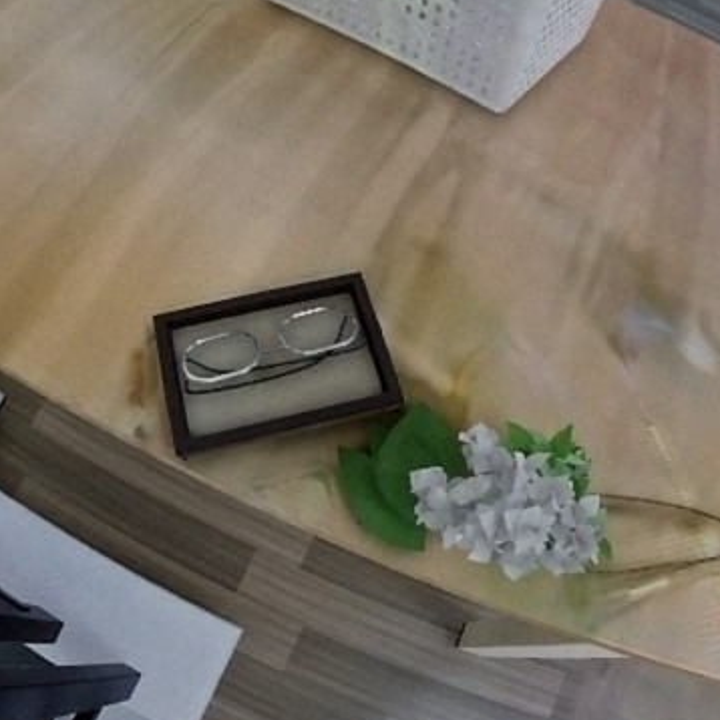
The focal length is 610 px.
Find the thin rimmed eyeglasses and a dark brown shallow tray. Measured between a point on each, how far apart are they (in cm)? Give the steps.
Thin rimmed eyeglasses: at (320, 334), depth ≈ 39.8 cm
Dark brown shallow tray: at (288, 397), depth ≈ 39.1 cm
Difference in the image plane ≈ 4.5 cm
Depth difference = 39.8 - 39.1 = 0.7 cm
Distance = √(difference in the image plane² + depth difference²) = √(4.5² + 0.7²) = 4.6 cm
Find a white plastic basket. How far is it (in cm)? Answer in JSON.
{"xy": [537, 1], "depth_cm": 42.8}
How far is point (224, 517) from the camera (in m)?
1.081
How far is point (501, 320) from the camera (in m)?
0.450
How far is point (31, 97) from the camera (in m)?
0.511
